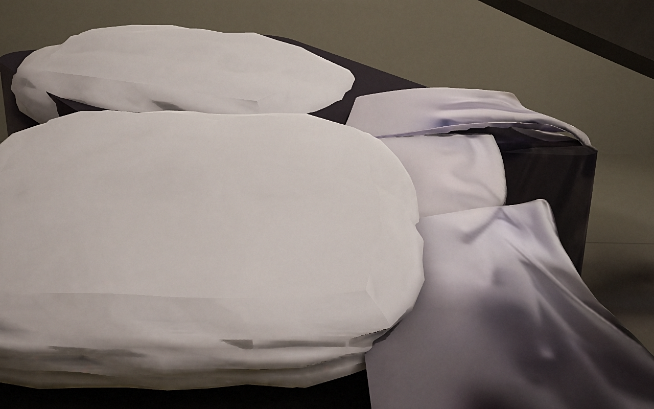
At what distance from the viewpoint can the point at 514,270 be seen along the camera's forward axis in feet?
1.912

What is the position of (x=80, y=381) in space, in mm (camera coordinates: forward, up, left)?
(519, -81, 112)

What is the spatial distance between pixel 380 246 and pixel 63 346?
0.553 ft

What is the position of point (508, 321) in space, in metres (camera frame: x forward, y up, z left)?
(0.548, -0.057, -0.088)

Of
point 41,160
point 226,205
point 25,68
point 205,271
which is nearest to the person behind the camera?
point 205,271

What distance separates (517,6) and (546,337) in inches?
17.01

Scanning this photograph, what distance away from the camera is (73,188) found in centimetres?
62.9

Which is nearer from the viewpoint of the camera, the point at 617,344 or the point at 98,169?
the point at 617,344

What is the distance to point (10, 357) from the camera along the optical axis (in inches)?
20.30

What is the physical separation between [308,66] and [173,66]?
4.40 inches

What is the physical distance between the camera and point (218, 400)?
54.4 centimetres

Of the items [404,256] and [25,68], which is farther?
[25,68]

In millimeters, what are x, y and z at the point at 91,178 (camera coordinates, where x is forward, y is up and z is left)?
(639, 15, 133)

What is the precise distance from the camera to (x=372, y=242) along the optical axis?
0.587m

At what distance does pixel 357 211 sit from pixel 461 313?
9.6 centimetres

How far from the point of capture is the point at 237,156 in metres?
0.673

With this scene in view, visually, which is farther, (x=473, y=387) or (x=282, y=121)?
(x=282, y=121)

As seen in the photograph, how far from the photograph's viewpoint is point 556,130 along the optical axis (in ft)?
2.748

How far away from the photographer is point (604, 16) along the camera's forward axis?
0.127 meters

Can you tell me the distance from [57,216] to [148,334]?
0.119 meters

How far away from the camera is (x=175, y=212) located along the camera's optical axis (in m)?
0.607

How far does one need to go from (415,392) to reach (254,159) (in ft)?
0.704

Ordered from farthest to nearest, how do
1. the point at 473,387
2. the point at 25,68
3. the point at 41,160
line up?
the point at 25,68 > the point at 41,160 > the point at 473,387
